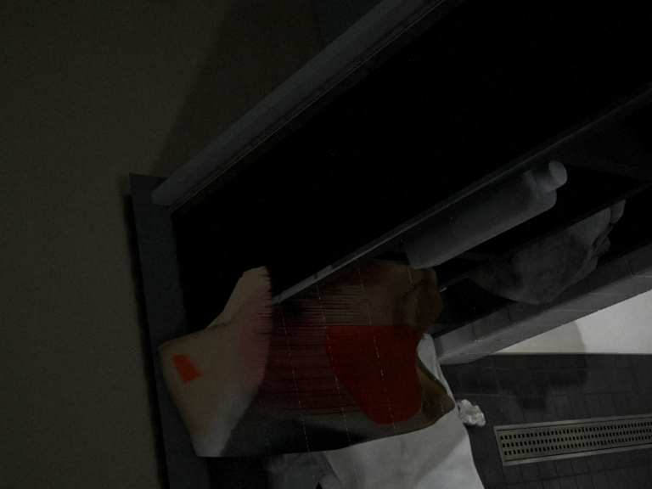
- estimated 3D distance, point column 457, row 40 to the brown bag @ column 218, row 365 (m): 0.52
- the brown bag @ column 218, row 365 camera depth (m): 1.24
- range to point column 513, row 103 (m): 0.94
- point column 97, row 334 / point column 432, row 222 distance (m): 0.54
